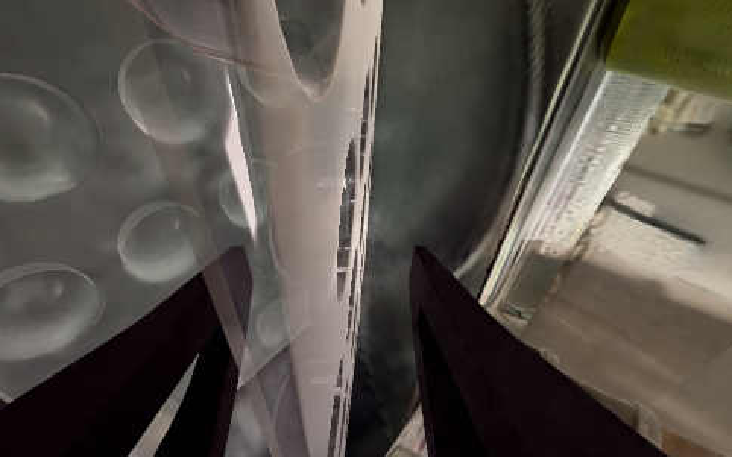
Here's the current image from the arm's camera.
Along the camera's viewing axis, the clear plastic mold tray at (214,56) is 0.018 metres out.
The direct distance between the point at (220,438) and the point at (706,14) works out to 0.227 metres.
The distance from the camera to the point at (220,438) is 0.075 metres.
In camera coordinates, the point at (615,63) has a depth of 0.186 metres.
